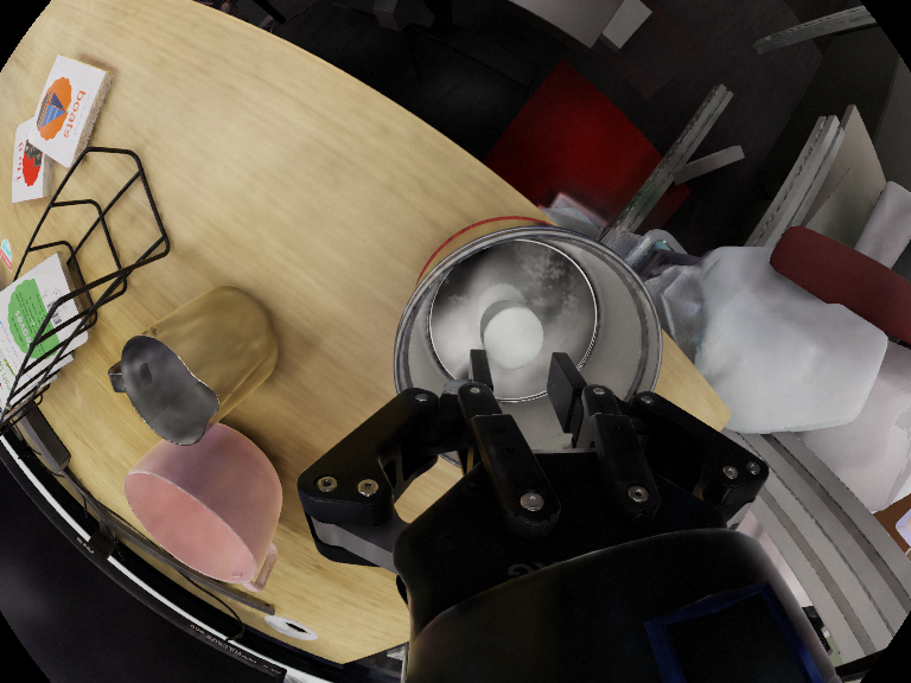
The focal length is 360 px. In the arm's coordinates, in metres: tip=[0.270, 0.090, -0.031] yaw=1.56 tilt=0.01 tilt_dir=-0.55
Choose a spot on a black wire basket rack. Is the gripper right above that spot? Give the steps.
Black wire basket rack: pixel (89, 313)
Going straight down, the gripper lands at: (515, 364)
Error right in the image ≈ -0.295 m
Error up in the image ≈ 0.020 m
Image right, in the arm's axes = (cos(yaw), sin(yaw)) = (cos(1.56), sin(1.56)) = (0.011, 1.000)
Image up, in the arm's axes = (-sin(yaw), cos(yaw)) = (-1.000, 0.011)
Move = error right × image right + error up × image up = -0.295 × (0.011, 1.000) + 0.020 × (-1.000, 0.011) = (-0.023, -0.295) m
Goal = tip + move = (0.270, 0.090) + (-0.023, -0.295) = (0.247, -0.205) m
Length of the move = √((-0.023)² + (-0.295)²) = 0.296 m
Lined up (within 0.02 m)? 0.296 ≥ 0.02, so no
